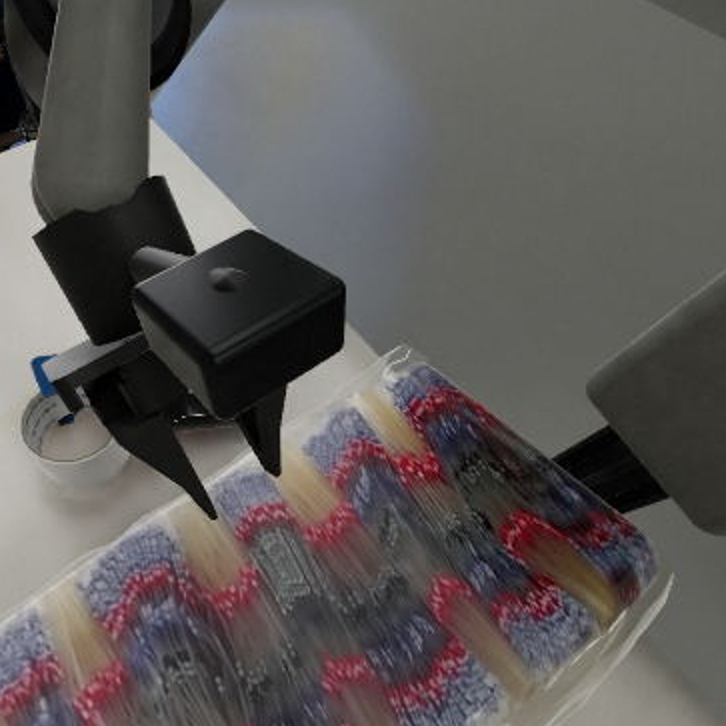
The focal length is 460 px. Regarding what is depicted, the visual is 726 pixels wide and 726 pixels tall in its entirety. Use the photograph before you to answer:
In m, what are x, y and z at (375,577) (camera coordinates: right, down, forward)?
(-0.001, 0.138, 0.270)

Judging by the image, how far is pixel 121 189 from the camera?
0.148 m

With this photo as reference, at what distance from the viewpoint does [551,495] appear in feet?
1.115

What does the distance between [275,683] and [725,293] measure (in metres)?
0.391

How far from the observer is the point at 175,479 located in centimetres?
17.3

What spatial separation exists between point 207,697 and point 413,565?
14.5 cm

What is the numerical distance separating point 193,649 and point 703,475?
0.413 meters

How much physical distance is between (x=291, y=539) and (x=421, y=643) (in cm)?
9.5

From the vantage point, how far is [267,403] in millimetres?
197

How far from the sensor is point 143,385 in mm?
152

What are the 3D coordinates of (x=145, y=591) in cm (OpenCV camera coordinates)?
(-13.5, 14.2, 22.4)

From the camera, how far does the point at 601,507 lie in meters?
0.344

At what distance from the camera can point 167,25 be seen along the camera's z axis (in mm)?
158

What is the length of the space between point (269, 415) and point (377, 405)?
6.13 inches

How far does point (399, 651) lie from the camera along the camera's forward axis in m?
0.251

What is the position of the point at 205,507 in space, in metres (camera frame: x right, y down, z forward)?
(-0.080, 0.073, 0.194)

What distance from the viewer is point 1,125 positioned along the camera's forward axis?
100.7 centimetres
